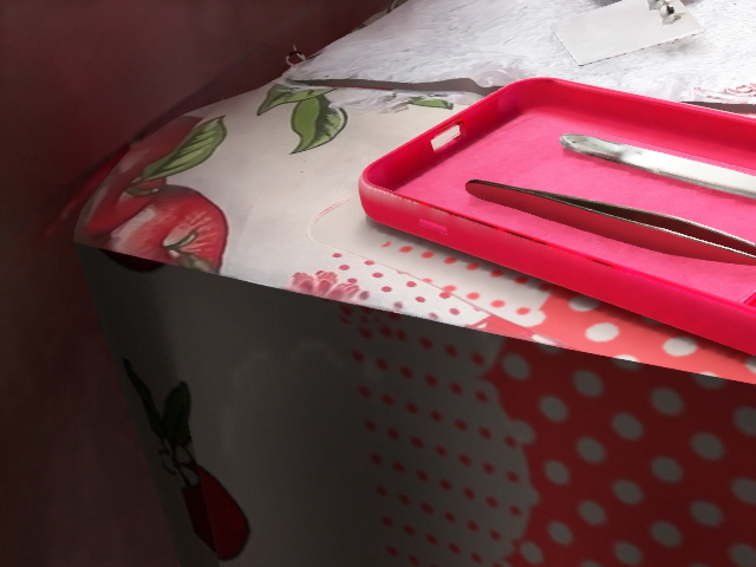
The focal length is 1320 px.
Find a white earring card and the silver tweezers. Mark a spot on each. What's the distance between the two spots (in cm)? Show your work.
White earring card: pixel (595, 27), depth ≈ 41.4 cm
Silver tweezers: pixel (564, 212), depth ≈ 32.6 cm
Difference across the image ≈ 6.6 cm
Depth difference = 41.4 - 32.6 = 8.8 cm
Total distance = √(difference across the image² + depth difference²) = √(6.6² + 8.8²) = 11.0 cm
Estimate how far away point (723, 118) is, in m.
0.34
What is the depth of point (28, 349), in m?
0.41
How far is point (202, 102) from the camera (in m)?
0.47
